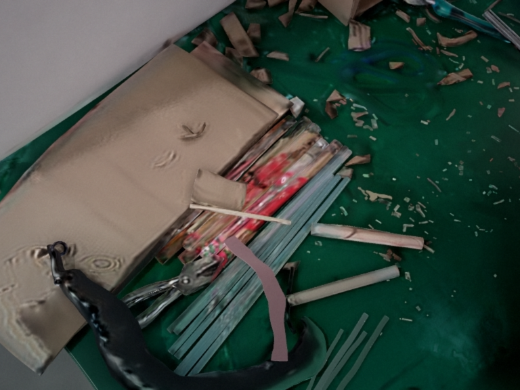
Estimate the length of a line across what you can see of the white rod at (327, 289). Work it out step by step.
Real size ≈ 12.7 cm
Opposite edges: (287, 301), (398, 269)
Size in pixels = sqrt((398 - 287)^2 + (301 - 269)^2) = 116 px
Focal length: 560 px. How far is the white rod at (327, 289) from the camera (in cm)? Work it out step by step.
Distance = focal length * real size / size in pixels = 560 * 12.7 / 116 = 61.3 cm
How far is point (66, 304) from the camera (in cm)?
62.3
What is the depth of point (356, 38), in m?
0.779
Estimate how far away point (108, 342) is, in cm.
57.4
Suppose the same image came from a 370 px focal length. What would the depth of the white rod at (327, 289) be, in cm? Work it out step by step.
Distance = focal length * real size / size in pixels = 370 * 12.7 / 116 = 40.5 cm
